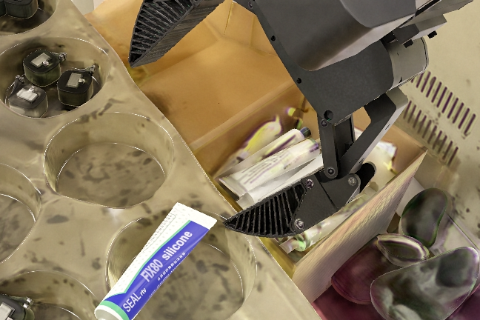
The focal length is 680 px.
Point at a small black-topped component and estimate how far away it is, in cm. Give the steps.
Pixel: (81, 89)
Edge pixels: (57, 85), (93, 85)
Apparent size = 93 − 57 = 36 px
True size ≈ 3.2 cm
Depth = focal length × true size ÷ apparent size = 680 × 3.2 ÷ 36 = 60.4 cm
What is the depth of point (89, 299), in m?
0.478
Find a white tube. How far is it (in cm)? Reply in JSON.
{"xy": [245, 178], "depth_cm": 72.5}
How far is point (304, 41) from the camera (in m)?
0.219
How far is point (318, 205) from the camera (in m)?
0.363
